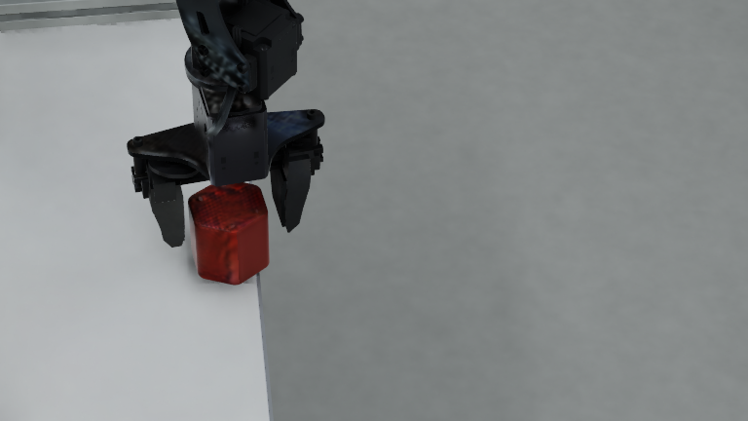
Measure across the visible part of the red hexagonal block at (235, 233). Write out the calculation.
Real size ≈ 4.2 cm
Endpoints: (190, 237), (268, 231)
Apparent size = sqrt((268 - 190)^2 + (237 - 231)^2) = 78 px
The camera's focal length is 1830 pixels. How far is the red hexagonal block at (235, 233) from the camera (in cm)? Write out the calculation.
Depth = focal length * real size / apparent size = 1830 * 4.2 / 78 = 98.5 cm
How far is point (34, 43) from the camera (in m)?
1.131
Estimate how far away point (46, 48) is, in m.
1.128
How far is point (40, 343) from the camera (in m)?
0.950
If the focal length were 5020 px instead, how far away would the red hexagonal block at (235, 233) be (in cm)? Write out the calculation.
Depth = focal length * real size / apparent size = 5020 * 4.2 / 78 = 270.3 cm
